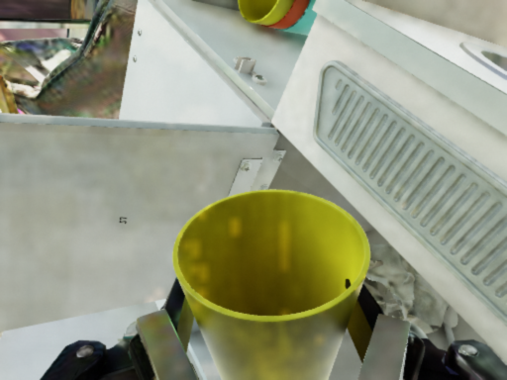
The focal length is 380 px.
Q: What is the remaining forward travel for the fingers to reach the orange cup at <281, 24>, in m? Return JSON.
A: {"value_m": 0.318}
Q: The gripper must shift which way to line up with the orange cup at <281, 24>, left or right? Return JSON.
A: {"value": "right"}
